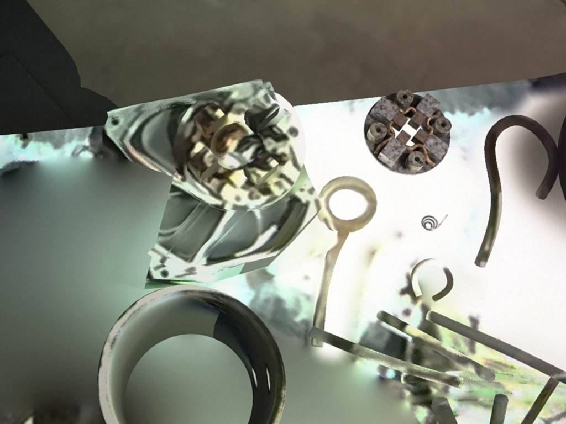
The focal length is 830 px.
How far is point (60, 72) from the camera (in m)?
1.440
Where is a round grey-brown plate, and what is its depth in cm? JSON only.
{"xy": [428, 143], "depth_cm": 56.9}
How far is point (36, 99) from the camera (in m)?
1.417
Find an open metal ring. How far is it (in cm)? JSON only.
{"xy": [433, 261], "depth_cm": 55.4}
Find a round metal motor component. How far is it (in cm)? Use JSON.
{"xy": [267, 142], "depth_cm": 53.2}
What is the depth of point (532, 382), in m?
0.534
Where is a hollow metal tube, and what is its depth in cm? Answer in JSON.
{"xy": [113, 378], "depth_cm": 41.1}
